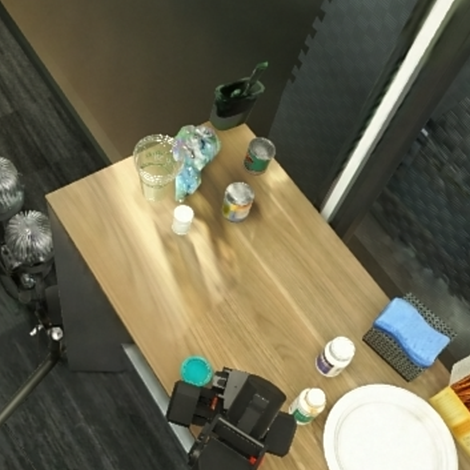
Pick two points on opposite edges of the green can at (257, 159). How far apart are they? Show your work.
True span ≈ 7.5 cm
Edges: (253, 174), (265, 138)
Span in pixels = √((265 - 253)² + (174 - 138)²) = 38 px
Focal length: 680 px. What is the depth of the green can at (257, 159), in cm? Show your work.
Depth = focal length · true span / span in pixels = 680 · 7.5 / 38 = 134.2 cm
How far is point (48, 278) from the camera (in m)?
2.404
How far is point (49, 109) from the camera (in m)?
2.771
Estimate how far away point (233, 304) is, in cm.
122.9
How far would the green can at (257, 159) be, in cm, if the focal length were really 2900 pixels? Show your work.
Depth = focal length · true span / span in pixels = 2900 · 7.5 / 38 = 572.4 cm
